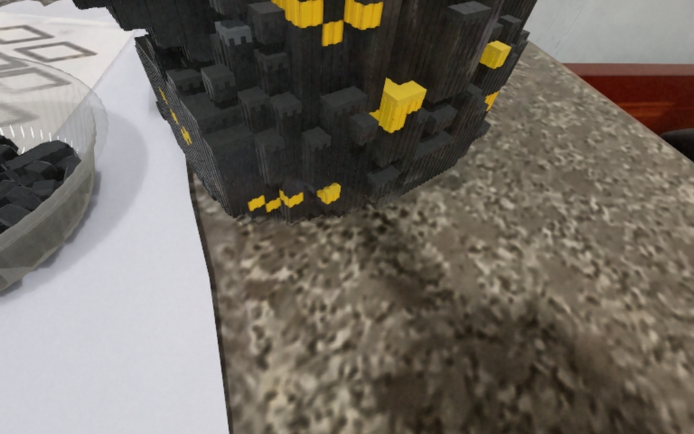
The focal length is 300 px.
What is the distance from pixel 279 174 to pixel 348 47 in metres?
0.05

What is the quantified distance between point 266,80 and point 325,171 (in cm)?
3.8

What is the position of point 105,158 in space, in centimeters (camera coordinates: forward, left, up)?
(16.6, 13.4, 3.2)

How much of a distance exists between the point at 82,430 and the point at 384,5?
0.520 ft

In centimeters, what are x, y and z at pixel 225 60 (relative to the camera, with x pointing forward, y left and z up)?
(9.1, 3.7, 4.8)

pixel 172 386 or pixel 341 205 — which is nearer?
pixel 172 386

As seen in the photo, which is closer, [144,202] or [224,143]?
[224,143]

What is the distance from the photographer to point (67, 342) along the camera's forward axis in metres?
0.11

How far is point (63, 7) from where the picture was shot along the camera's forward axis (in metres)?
0.27

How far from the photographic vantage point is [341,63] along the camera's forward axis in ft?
0.31

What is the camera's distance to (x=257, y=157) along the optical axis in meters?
0.11

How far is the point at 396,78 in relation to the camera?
107 millimetres

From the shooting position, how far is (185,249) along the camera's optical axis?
132mm

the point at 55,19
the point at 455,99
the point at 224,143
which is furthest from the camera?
the point at 55,19

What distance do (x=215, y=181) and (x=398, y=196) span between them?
0.10 m

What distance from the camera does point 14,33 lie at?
0.24m

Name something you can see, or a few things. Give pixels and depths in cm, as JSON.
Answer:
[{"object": "black brick", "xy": [49, 155], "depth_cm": 14.0}]

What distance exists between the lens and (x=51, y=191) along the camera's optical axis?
126mm
